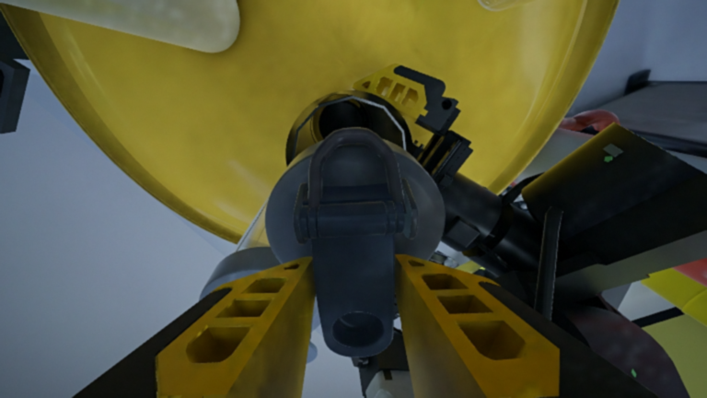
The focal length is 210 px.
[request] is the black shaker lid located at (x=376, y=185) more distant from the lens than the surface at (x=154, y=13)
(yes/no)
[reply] no
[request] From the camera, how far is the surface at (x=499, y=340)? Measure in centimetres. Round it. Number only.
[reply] 5
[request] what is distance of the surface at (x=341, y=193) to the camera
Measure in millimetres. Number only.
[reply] 80
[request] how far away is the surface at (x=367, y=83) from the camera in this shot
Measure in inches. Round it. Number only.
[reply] 6
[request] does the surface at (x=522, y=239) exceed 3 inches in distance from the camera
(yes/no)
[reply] yes
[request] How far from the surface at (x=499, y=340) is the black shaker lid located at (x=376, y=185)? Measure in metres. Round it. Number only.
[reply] 0.06
